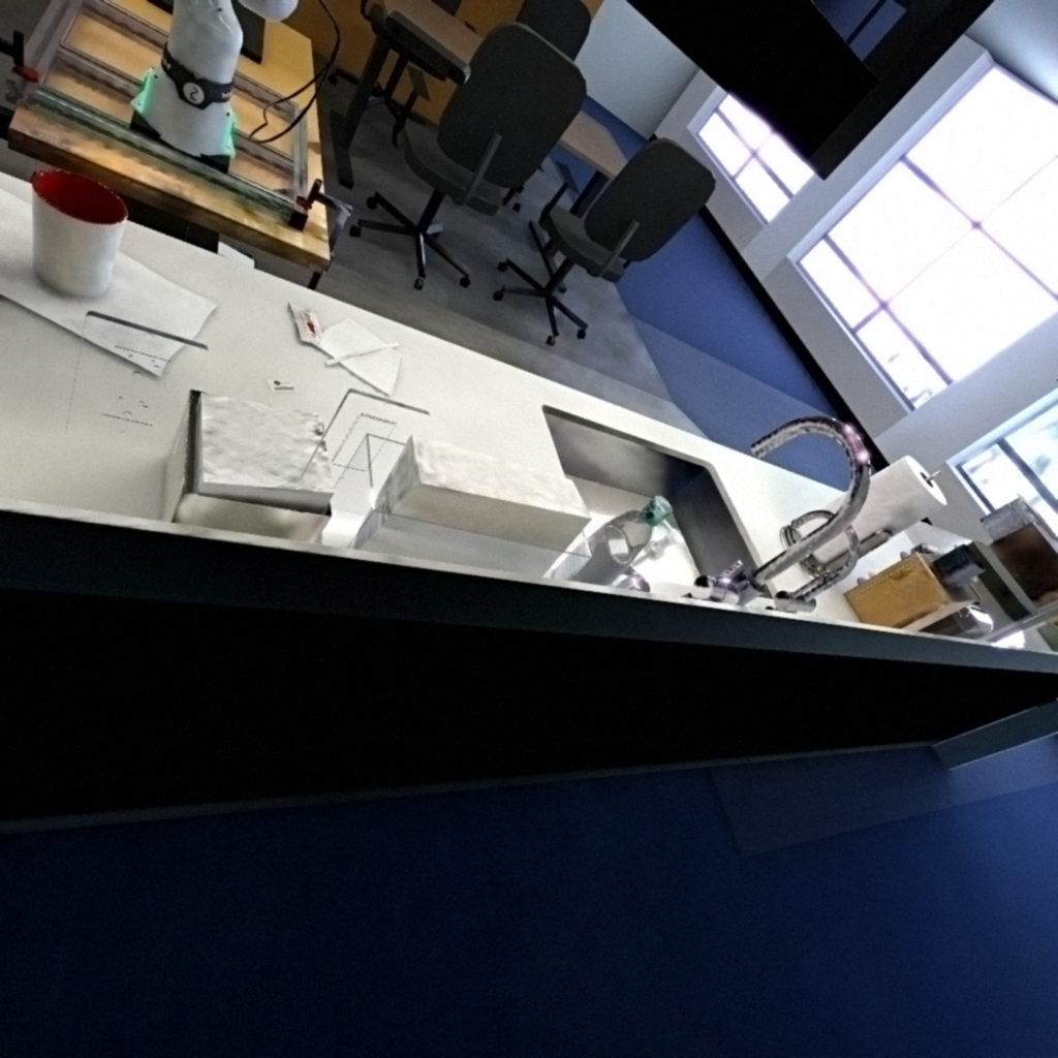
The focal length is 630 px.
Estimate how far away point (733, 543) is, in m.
1.522
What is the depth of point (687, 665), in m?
1.238
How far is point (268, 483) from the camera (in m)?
0.620
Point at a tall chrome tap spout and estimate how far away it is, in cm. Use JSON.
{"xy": [840, 434], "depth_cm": 103.4}
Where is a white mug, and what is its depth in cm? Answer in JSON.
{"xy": [80, 270], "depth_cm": 74.5}
